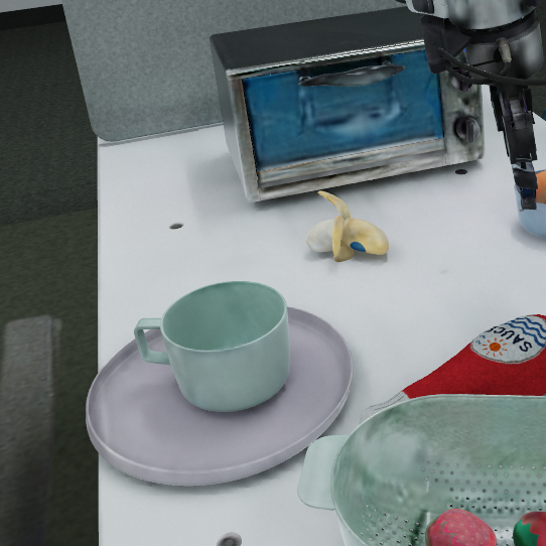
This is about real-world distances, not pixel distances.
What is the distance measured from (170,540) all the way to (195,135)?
3.067 ft

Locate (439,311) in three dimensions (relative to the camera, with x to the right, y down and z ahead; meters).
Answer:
(0.193, 0.045, 0.961)

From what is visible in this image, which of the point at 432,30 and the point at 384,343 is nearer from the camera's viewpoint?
the point at 432,30

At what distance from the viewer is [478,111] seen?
1.233 m

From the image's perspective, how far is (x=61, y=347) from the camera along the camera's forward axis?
2.058 m

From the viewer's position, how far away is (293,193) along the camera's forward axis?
1242 mm

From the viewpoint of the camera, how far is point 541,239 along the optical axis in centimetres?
106.7

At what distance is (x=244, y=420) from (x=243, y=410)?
0.050 feet

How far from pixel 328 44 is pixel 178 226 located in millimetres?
347

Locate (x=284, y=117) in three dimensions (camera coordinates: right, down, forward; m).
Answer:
(0.017, -0.223, 1.189)

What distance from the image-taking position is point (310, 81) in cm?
112.3

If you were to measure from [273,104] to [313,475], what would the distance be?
2.191ft

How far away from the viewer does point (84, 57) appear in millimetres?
1473

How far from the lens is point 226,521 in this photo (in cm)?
74.4

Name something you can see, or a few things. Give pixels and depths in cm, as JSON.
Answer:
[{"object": "green cup", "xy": [242, 320], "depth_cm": 93.0}, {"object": "red fruit", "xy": [465, 538], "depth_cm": 63.0}, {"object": "peeled toy banana", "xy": [357, 238], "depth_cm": 107.6}]

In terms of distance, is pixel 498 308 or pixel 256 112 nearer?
pixel 498 308

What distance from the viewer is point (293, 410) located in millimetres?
844
